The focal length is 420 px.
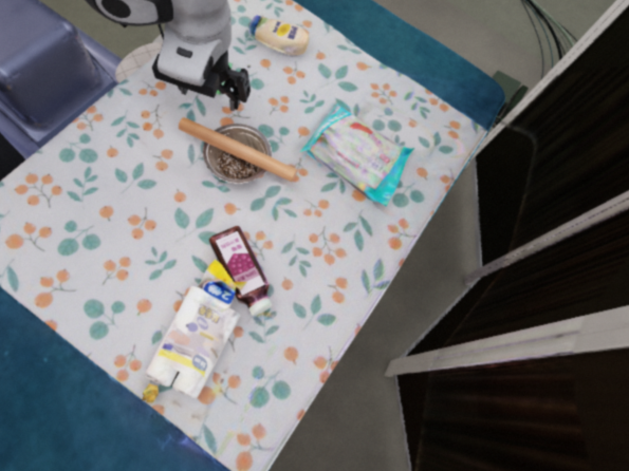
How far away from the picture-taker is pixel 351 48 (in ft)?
3.35

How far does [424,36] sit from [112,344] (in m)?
1.00

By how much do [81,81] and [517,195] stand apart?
1.31 metres

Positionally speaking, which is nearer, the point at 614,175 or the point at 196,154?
the point at 196,154

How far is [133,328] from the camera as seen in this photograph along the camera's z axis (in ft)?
2.38

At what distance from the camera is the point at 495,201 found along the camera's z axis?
1.53m

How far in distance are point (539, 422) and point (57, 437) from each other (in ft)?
2.57

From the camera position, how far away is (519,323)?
0.85m

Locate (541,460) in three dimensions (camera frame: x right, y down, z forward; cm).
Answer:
(38.1, 37.9, 70.5)

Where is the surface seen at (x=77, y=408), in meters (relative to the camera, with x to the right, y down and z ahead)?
(-0.381, 0.278, 0.673)

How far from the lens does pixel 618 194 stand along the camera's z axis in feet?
3.20

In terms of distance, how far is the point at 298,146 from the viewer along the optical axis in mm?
901

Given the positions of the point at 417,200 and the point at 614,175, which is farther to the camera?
the point at 614,175

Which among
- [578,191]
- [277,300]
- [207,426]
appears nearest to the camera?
[207,426]

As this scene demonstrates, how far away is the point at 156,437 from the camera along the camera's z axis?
675 mm

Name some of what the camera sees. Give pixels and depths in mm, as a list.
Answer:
- dark purple juice bottle [246,270]: 747 mm
- cream mayonnaise bottle [283,37]: 951 mm
- wooden rolling pin [227,145]: 799 mm

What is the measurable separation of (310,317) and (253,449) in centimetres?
23.7

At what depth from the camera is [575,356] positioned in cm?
62.1
